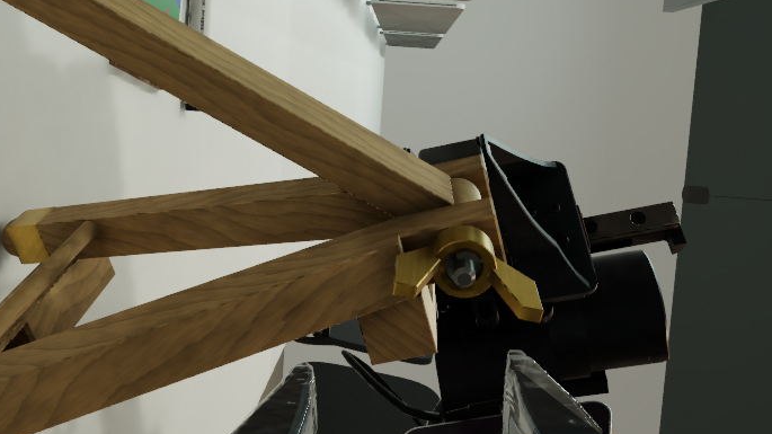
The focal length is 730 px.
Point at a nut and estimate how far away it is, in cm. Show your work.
Position in the image: (405, 283)
Opposite edges: (401, 254), (532, 279)
Apparent span = √((532 - 401)² + (279 - 254)²) = 133 px
Physical span ≈ 3.2 cm
Depth = focal length · physical span / apparent span = 730 · 3.2 / 133 = 17.6 cm
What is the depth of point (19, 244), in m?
0.278
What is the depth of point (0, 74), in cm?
28.2
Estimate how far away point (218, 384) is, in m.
0.688
